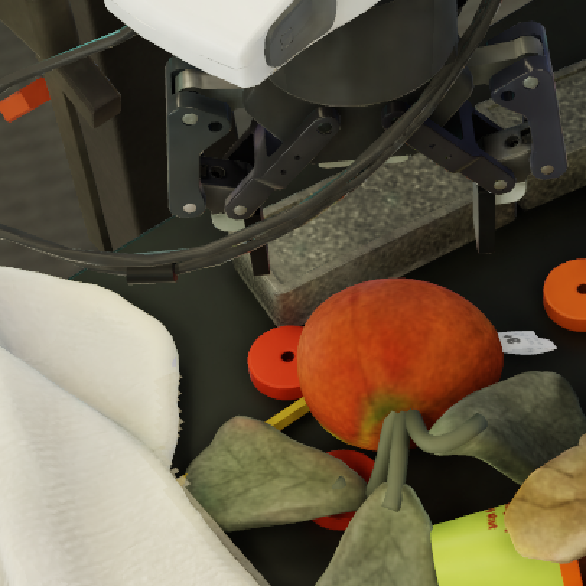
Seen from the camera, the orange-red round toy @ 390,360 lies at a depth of 0.886 metres.
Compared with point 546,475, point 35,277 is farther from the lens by 0.140 metres.
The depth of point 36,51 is 1.065 metres.
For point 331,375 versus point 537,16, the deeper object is point 537,16.
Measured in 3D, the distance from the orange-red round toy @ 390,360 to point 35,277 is 0.190 metres.
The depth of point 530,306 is 0.981 metres.
